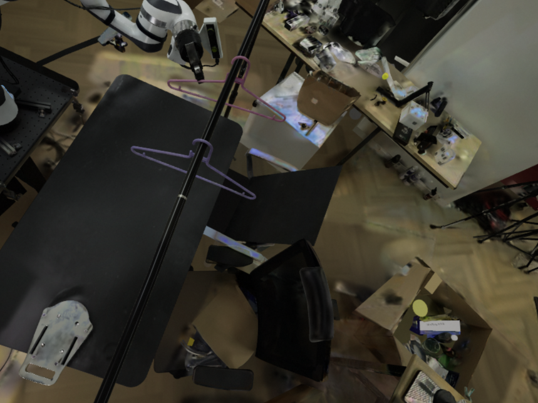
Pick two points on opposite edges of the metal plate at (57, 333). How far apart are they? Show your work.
True size ≈ 16.4 cm
Opposite edges: (34, 333), (77, 350)
Size in pixels = √((77 − 34)² + (350 − 333)²) = 46 px
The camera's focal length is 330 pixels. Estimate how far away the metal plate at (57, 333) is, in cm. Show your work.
Distance = focal length × true size / size in pixels = 330 × 16.4 / 46 = 117.7 cm
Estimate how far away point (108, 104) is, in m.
1.601
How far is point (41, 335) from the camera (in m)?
1.197
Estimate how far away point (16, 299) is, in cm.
122.0
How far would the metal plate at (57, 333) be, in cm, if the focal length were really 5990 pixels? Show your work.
Distance = focal length × true size / size in pixels = 5990 × 16.4 / 46 = 2135.6 cm
